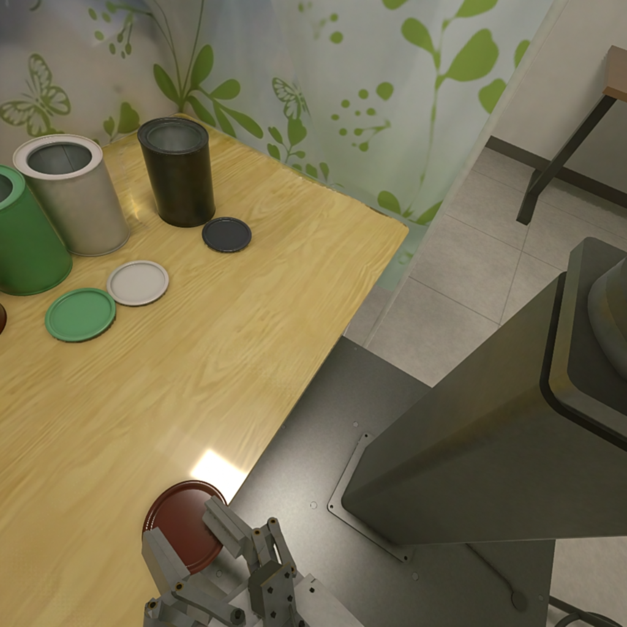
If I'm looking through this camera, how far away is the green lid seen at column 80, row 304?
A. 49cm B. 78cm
A
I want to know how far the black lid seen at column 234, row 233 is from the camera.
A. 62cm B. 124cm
A
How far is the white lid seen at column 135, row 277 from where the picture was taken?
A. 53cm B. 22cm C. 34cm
A
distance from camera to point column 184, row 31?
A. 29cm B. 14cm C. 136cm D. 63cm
D
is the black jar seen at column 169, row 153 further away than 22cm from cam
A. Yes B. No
A
